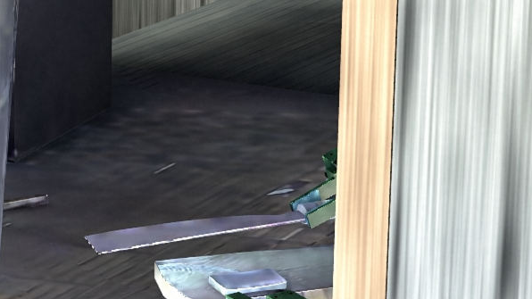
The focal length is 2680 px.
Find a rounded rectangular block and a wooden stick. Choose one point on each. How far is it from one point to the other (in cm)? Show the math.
Rounded rectangular block: at (224, 281), depth ~ 371.6 cm
Wooden stick: at (9, 206), depth ~ 459.8 cm
Offset across the image ~ 40.3 cm
Depth offset = 459.8 - 371.6 = 88.2 cm
Distance = sqrt(offset across the image**2 + depth offset**2) = sqrt(40.3**2 + 88.2**2) = 97.0 cm
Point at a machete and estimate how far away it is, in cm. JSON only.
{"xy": [211, 227], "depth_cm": 380.2}
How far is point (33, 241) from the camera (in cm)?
443.0
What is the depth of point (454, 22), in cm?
314.3
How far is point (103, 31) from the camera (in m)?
5.256
